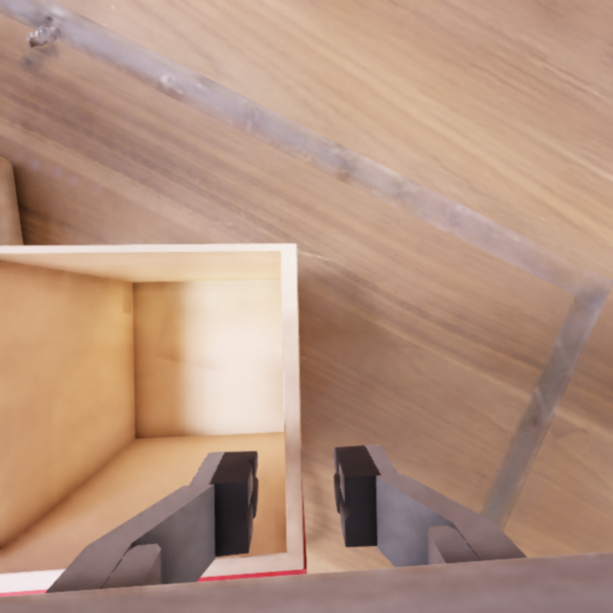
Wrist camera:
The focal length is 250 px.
Prompt: How far must I translate sideways so my jaws align with the spot at 73,361 (mm)?
Response: left by 107 millimeters

Prompt: Sideways, where's the spot at 279,285 compared to the fingertips (mm)?
Response: left by 10 millimeters

Prompt: Is the spot at 327,341 left or right of the robot hand?
Response: right

Prompt: How far to go forward till I'm level with the spot at 327,341 (mm)?
Response: about 92 millimeters

Prompt: For the tool to point directly at the spot at 279,285, does it move up or down in the camera picture?
Response: up

